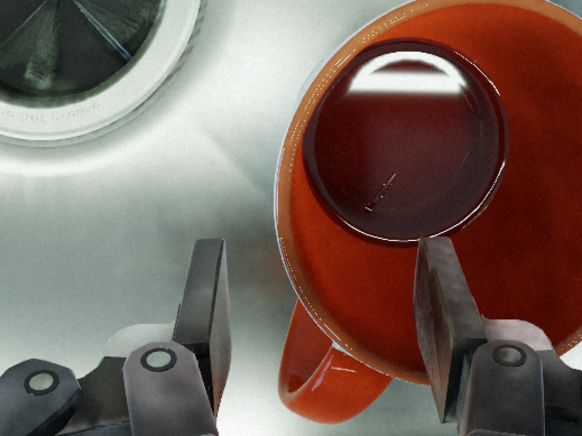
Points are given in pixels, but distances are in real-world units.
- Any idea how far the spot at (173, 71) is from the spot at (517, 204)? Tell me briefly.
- 12.5 cm or so.
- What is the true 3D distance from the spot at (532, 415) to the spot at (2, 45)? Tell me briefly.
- About 23.9 cm.
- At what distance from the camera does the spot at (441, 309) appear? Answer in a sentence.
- It's 12.8 cm away.
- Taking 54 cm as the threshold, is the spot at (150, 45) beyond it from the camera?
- No
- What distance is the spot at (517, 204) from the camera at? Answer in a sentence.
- The spot at (517, 204) sits about 20.9 cm away.
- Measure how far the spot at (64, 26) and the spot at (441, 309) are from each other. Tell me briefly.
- About 20.0 cm apart.
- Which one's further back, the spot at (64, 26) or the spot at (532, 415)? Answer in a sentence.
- The spot at (64, 26) is farther.
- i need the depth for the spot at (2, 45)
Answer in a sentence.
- The spot at (2, 45) sits about 25.7 cm away.
